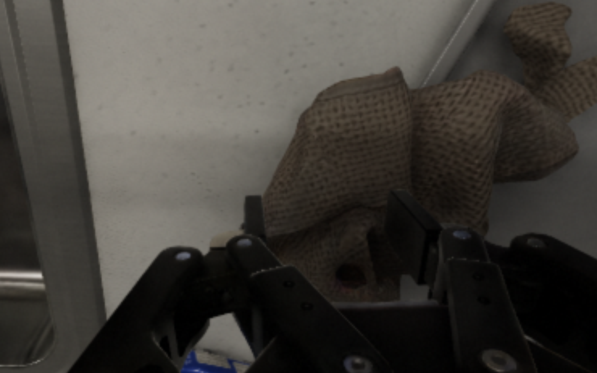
The spot at pixel <391, 150> is it farther from camera than the spot at pixel <328, 364>? True or false?
True
Camera distance of the spot at pixel <186, 62>?
Depth: 262 mm.
Give me the depth of the spot at pixel <213, 146>.
It's roughly 286 mm from the lens.
Estimate the camera's range to the spot at pixel <186, 228>.
Roughly 308 mm.
depth of the spot at pixel <486, 4>
About 260 mm.
Give me the direct distance from the spot at pixel <486, 4> to the spot at pixel <213, 146>.
It's about 190 mm.
What's the depth of the spot at pixel <292, 28> in this frame?
Approximately 265 mm.
